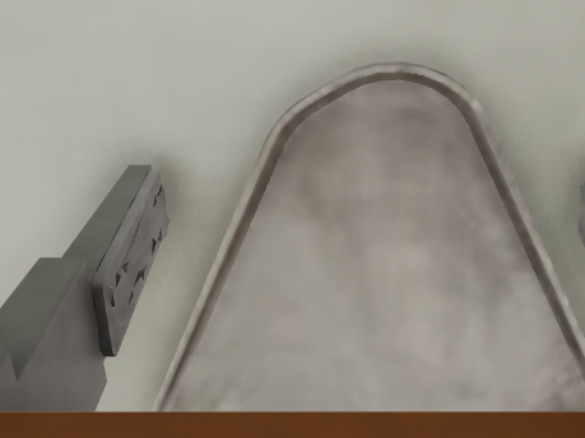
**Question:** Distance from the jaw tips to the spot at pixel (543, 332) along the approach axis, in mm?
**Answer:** 10 millimeters

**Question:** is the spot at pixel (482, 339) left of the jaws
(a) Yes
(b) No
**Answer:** (b) No

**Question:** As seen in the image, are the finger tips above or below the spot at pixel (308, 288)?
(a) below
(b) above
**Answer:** (b) above

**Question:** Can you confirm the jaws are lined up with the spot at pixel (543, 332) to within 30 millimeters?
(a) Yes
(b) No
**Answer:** (b) No

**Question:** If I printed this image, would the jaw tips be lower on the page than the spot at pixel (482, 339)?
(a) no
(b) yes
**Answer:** (a) no

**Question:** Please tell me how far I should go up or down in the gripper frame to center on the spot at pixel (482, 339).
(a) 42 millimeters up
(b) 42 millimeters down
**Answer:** (b) 42 millimeters down

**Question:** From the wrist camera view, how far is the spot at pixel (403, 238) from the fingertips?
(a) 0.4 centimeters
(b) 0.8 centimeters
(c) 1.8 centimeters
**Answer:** (c) 1.8 centimeters

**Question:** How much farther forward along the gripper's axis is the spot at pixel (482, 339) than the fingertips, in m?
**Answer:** 0.007 meters

